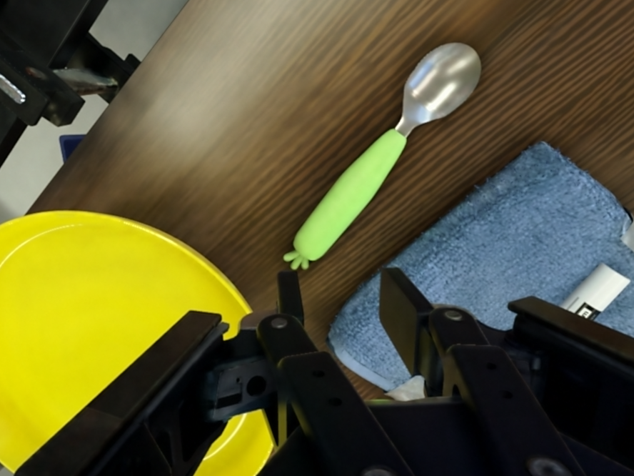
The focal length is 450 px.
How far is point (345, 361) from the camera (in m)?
0.27
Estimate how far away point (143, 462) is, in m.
0.07
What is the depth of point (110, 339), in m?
0.24
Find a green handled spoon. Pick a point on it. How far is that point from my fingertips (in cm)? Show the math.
Where the fingertips would meet: at (337, 292), depth ≈ 16.9 cm
Green handled spoon: at (449, 70), depth ≈ 23.6 cm
Forward = object depth - fingertip depth = 23.6 - 16.9 = 6.7 cm
Right of the fingertips ≈ 6.7 cm
Down from the fingertips ≈ -10.5 cm
Total distance = sqrt(forward^2 + right^2 + down^2) = sqrt(6.7^2 + 6.7^2 + (-10.5)^2) = 14.1 cm
